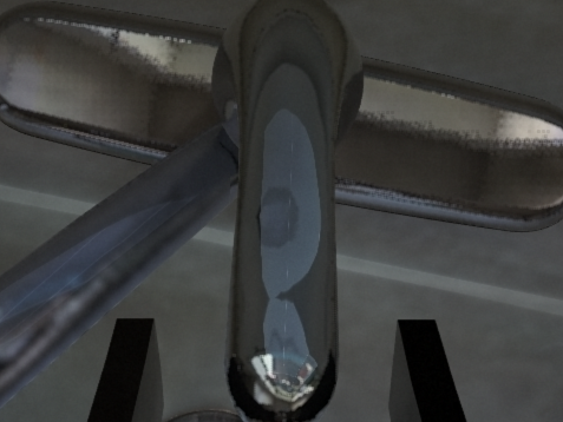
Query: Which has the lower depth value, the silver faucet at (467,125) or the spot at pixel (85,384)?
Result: silver faucet at (467,125)
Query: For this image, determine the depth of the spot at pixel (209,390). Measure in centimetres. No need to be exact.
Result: 50
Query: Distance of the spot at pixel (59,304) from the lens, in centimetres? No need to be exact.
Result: 20
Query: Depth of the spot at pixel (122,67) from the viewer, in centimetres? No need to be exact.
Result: 29
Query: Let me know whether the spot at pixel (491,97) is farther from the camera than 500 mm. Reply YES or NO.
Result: NO
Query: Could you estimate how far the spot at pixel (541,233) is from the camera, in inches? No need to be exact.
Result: 12
